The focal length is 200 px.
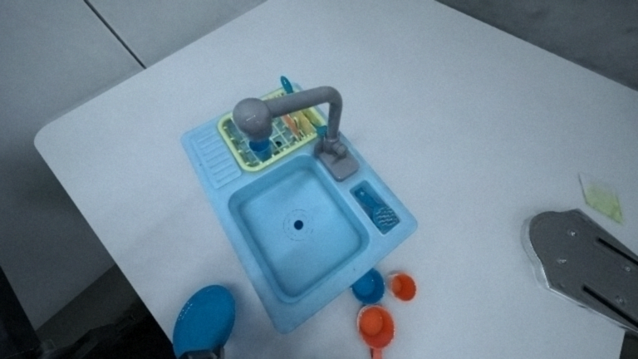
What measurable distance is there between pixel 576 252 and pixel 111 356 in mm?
1325

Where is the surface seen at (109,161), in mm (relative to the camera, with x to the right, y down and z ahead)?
(-489, -42, 470)

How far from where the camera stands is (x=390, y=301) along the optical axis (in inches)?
14.49

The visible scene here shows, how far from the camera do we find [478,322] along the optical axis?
358 millimetres

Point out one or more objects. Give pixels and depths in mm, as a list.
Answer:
- grey metal mounting plate (601,273): 372 mm
- orange mug (371,316): 356 mm
- light blue toy sink (327,234): 375 mm
- yellow dish rack (314,116): 408 mm
- orange cup (393,284): 376 mm
- blue plate (214,317): 308 mm

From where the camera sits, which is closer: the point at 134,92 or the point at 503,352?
the point at 503,352

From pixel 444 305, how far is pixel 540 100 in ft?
2.07

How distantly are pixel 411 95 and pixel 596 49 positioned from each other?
56.1 centimetres

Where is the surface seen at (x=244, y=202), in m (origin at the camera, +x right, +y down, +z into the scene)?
(-0.143, 0.044, 0.387)

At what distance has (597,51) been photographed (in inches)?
22.98

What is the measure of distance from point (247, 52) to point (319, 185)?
19.97 inches

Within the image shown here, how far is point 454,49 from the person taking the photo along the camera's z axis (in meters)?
0.64

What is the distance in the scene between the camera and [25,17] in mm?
396

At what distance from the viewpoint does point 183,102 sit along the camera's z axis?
0.54 m

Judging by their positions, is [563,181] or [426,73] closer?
[563,181]

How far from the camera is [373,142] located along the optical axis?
50.2 cm

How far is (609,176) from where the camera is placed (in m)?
0.47

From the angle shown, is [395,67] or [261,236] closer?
[261,236]
